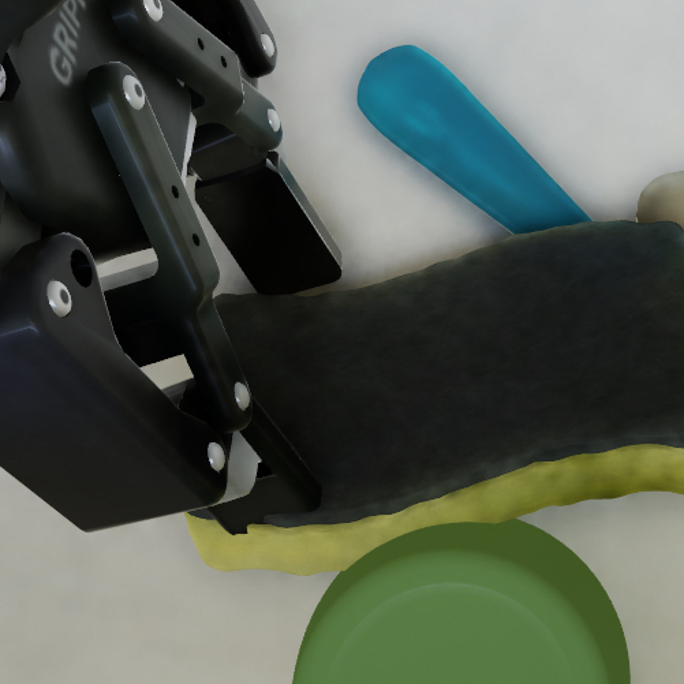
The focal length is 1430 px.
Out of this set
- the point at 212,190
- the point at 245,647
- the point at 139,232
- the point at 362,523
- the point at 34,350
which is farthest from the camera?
the point at 245,647

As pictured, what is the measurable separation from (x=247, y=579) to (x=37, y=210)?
147 millimetres

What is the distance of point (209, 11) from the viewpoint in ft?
1.05

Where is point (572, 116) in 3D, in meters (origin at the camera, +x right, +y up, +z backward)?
(0.057, 0.056, -0.355)

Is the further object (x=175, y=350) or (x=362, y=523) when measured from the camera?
(x=362, y=523)

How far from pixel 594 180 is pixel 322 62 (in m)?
0.08

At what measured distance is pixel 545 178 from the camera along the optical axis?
348 millimetres

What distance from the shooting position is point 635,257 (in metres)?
0.32

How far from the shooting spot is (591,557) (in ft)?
1.10

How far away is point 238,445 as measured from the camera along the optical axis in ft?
0.88

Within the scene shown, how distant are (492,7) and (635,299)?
0.311 feet

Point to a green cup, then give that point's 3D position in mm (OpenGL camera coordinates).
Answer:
(486, 662), at (25, -56, -249)

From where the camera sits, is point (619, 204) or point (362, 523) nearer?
point (362, 523)

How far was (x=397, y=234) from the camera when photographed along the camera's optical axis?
1.171ft

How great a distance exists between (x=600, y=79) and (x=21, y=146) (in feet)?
0.59

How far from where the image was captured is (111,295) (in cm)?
25.3

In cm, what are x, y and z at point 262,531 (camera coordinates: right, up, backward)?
(-1.6, -3.9, -29.3)

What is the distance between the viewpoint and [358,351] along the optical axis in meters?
0.32
